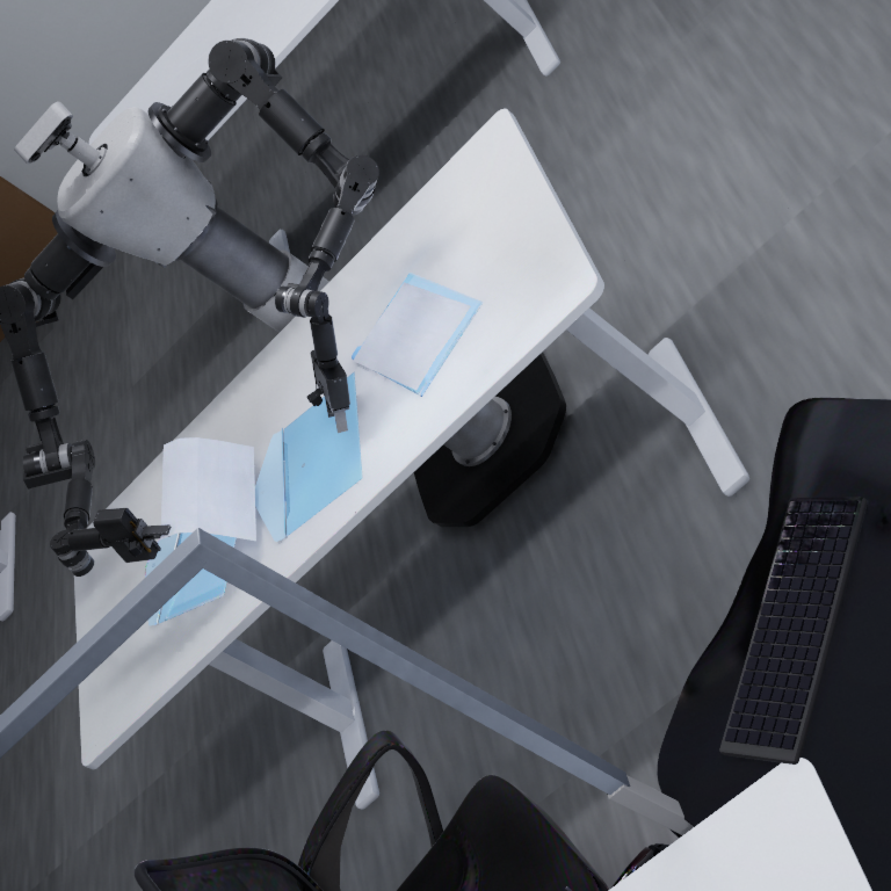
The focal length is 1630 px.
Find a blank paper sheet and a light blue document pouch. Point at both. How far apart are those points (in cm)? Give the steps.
Blank paper sheet: at (218, 487), depth ≈ 362.0 cm
Light blue document pouch: at (328, 465), depth ≈ 353.4 cm
Gap in the image plane ≈ 25.7 cm
Depth gap = 362.0 - 353.4 = 8.6 cm
Distance = sqrt(gap in the image plane^2 + depth gap^2) = sqrt(25.7^2 + 8.6^2) = 27.1 cm
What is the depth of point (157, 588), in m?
1.90
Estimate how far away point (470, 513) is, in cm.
433.9
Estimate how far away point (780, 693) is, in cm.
232.1
